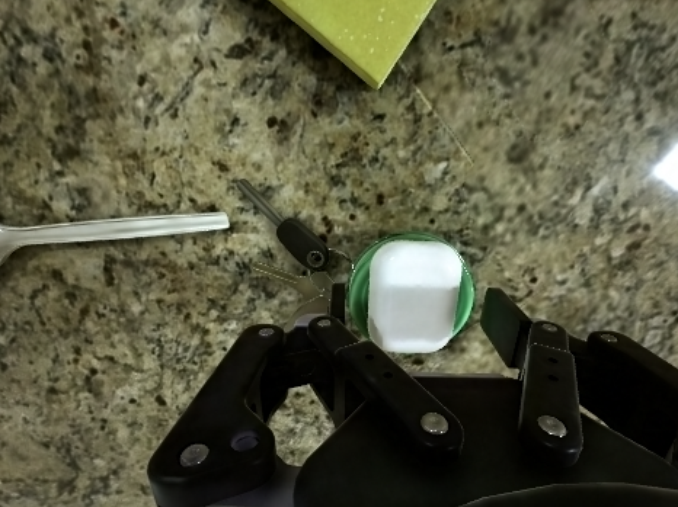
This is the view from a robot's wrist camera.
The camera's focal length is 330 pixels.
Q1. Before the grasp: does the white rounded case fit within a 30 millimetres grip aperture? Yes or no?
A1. no

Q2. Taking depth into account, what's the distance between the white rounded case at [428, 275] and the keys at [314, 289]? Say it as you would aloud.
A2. seventy-one millimetres

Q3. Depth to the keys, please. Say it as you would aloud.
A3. one hundred ninety-four millimetres

